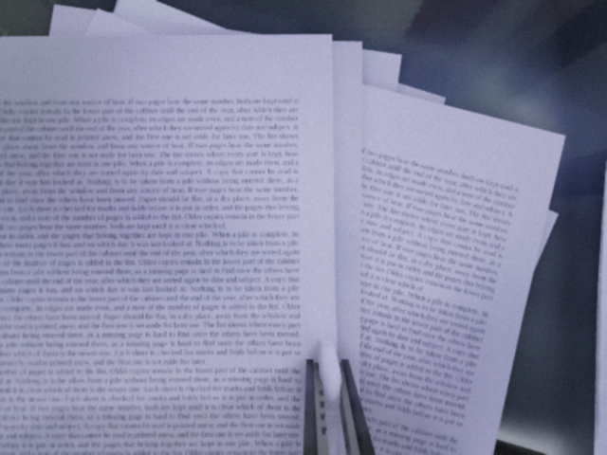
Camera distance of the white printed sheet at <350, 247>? Approximately 10 centimeters.
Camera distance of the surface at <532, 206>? Approximately 10 centimeters.
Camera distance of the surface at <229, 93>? Approximately 10 centimeters.
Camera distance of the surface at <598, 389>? Approximately 11 centimeters.
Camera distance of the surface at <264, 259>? Approximately 10 centimeters.
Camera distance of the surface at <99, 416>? Approximately 10 centimeters.
